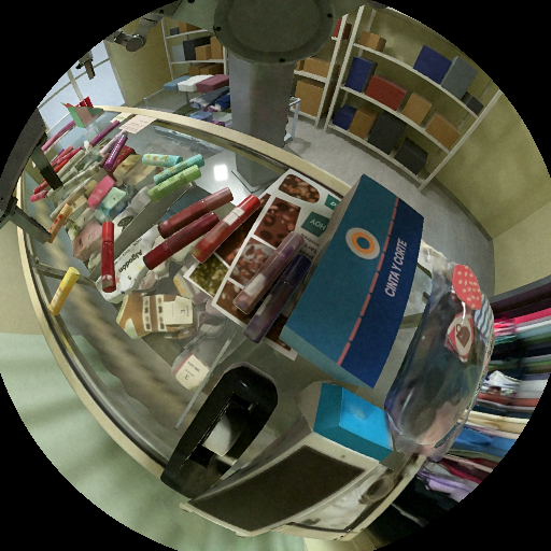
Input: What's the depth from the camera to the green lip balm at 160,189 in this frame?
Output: ~19.1 cm
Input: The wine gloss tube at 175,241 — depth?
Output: ~17.3 cm
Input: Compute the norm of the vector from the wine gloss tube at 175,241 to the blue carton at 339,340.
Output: ~16.2 cm
